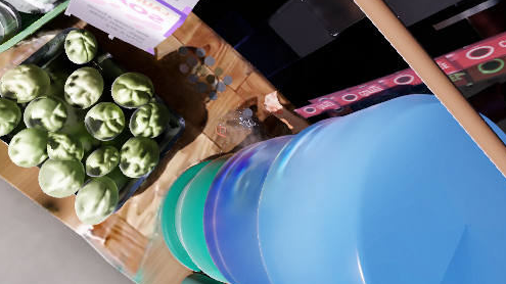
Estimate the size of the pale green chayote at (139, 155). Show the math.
True span ≈ 8.3 cm
Edges: (139, 135), (139, 177)
Apparent span = 177 - 135 = 42 px
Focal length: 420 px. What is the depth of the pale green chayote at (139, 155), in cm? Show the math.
Distance = focal length × true span / apparent span = 420 × 8.3 / 42 = 83.0 cm
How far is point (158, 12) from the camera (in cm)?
47.7
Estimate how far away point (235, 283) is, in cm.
64.1
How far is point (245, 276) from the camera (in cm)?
56.4
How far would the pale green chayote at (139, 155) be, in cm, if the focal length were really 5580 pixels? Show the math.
Distance = focal length × true span / apparent span = 5580 × 8.3 / 42 = 1102.7 cm
